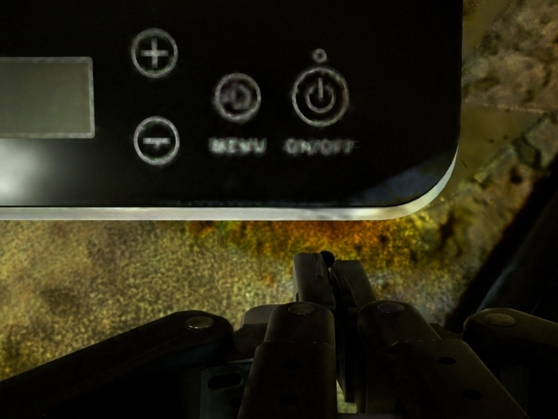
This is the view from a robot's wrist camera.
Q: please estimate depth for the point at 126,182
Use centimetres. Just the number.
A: 17.6
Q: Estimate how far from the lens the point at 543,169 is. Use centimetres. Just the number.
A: 22.1
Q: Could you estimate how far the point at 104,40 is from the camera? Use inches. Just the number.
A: 6.8
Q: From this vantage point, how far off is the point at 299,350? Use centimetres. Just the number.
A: 8.6
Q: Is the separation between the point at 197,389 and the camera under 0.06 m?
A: No.
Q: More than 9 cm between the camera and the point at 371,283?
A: Yes.
